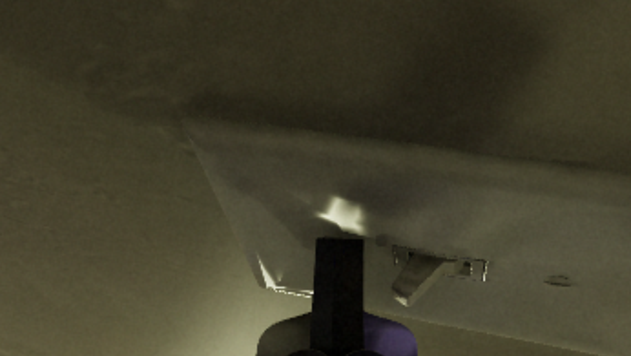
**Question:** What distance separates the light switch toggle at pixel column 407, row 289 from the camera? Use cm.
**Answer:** 14.1

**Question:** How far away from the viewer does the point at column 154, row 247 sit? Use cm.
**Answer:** 20.5

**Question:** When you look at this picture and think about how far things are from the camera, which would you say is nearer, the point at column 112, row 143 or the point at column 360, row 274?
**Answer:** point at column 360, row 274

